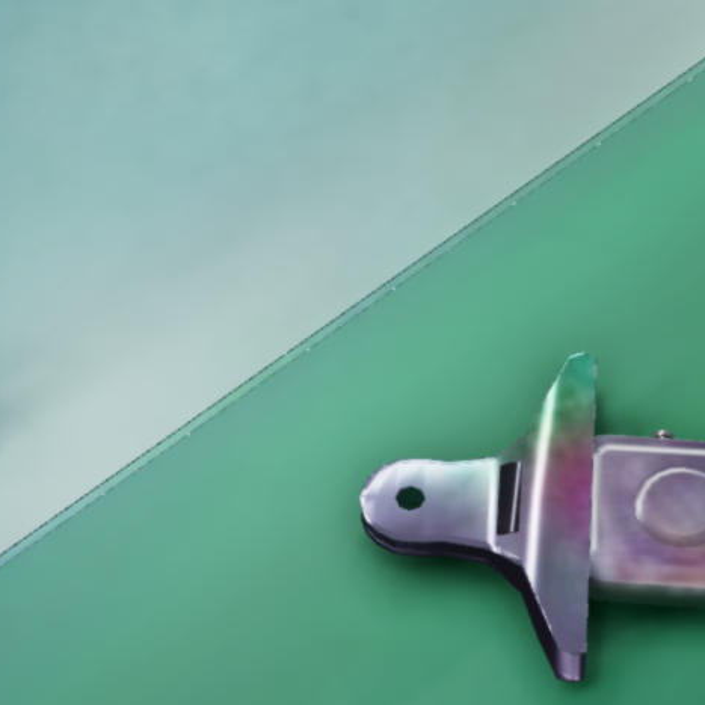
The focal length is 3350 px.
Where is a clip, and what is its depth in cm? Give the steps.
Pixel: (541, 476)
Opposite edges: (362, 509), (591, 518)
Size in pixels = √((591 - 362)² + (518 - 509)²) = 229 px
Actual size ≈ 4.8 cm
Distance = focal length · actual size / size in pixels = 3350 · 4.8 / 229 = 70.2 cm
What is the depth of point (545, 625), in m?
0.690
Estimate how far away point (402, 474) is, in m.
0.698
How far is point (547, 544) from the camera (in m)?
0.684
